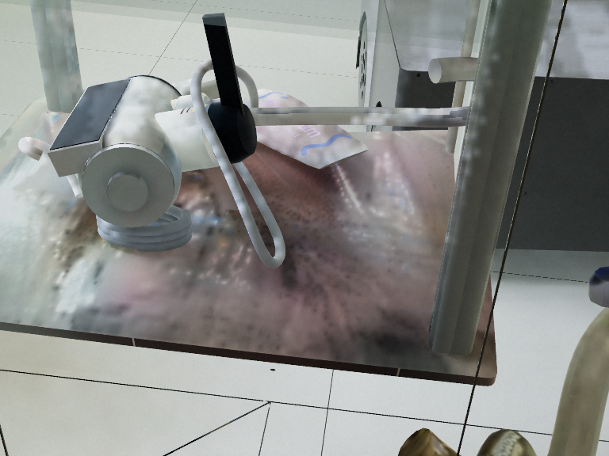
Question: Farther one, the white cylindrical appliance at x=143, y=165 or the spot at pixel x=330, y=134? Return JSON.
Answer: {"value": "spot at pixel x=330, y=134"}

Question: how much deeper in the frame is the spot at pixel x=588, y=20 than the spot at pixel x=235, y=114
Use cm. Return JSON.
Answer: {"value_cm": 61.2}

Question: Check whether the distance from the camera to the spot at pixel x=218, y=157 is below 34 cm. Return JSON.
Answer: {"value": false}

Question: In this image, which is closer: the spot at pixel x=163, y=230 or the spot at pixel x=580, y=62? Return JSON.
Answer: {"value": "spot at pixel x=163, y=230"}

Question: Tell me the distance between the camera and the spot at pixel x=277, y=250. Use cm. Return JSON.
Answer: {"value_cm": 55.2}

